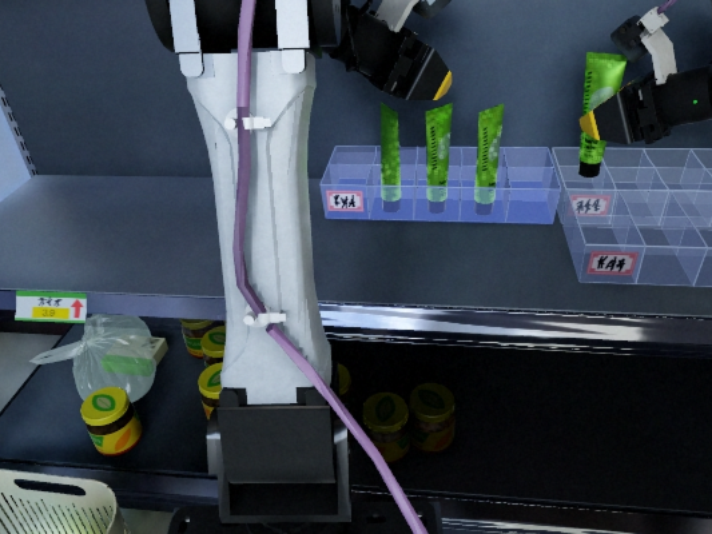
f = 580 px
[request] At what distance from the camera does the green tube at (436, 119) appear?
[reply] around 73.0 cm
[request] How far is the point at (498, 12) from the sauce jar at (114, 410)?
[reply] around 75.0 cm
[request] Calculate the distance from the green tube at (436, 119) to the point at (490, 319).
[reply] around 26.8 cm
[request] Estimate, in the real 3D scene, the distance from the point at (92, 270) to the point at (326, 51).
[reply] around 40.8 cm
